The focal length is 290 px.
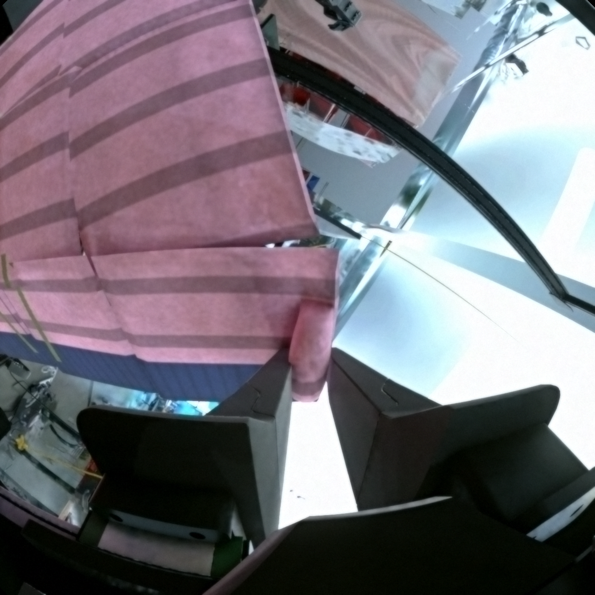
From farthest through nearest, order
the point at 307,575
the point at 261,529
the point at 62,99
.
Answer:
the point at 62,99
the point at 261,529
the point at 307,575

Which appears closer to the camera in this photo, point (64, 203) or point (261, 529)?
point (261, 529)

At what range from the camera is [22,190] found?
7.2 cm

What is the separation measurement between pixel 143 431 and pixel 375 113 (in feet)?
1.693

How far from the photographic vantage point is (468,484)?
30mm

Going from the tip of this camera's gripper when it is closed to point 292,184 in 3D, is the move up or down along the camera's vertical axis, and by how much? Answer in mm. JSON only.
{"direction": "up", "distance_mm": 56}

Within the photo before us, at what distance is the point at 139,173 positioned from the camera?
73 mm

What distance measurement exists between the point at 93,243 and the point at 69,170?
30 millimetres

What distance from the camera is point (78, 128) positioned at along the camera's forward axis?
0.219 feet

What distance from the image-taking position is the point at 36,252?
0.079 m

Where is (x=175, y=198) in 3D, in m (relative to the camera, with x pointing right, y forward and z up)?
(-0.036, 0.076, 0.029)

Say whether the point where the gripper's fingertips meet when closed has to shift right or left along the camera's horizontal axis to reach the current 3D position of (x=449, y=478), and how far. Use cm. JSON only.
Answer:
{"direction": "right", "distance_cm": 2.0}

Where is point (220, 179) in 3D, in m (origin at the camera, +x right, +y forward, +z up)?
(-0.022, 0.075, 0.034)

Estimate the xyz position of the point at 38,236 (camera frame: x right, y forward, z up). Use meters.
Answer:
(-0.100, 0.077, 0.024)

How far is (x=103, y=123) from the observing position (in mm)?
67

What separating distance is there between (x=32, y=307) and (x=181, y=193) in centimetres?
9.9

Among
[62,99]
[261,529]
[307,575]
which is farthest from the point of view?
[62,99]

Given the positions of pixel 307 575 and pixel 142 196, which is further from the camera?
pixel 142 196

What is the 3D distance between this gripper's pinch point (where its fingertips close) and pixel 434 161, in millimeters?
480

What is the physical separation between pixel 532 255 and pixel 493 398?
660mm

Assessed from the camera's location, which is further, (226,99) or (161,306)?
(161,306)

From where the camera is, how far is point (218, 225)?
0.259 feet

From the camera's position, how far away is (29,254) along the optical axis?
79 mm

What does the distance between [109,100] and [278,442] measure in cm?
11.5

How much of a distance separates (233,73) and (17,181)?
0.098 m

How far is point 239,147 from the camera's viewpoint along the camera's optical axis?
0.238 feet

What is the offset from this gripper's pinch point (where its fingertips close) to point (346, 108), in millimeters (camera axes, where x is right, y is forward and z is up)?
(79, 304, 349)
